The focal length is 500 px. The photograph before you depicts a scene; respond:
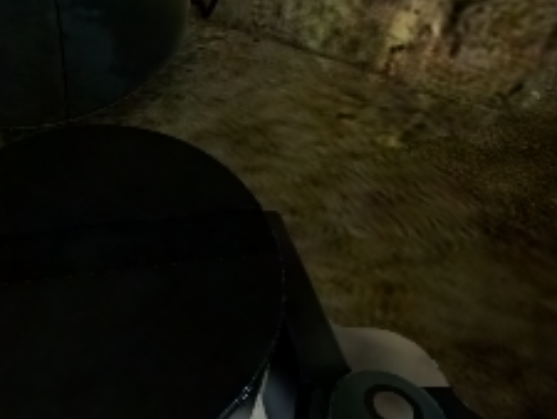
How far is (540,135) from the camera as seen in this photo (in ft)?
1.450

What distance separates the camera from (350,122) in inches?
16.13

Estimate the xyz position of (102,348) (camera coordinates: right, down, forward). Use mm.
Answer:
(-22, 16, 61)

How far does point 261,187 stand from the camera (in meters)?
0.345

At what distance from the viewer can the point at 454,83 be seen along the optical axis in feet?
1.474

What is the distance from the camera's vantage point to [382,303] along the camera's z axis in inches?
12.16

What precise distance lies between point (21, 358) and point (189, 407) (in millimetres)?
20

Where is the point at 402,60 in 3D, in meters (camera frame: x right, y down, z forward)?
(0.094, -0.129, 0.448)

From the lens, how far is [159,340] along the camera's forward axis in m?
0.063

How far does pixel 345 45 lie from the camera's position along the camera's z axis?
453 mm

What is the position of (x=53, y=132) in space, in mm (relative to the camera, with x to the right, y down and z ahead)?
(-40, -13, 81)

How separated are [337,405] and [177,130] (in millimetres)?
323

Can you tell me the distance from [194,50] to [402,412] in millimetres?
422

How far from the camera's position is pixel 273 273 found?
7.3 centimetres

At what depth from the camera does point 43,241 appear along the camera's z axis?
0.225 ft
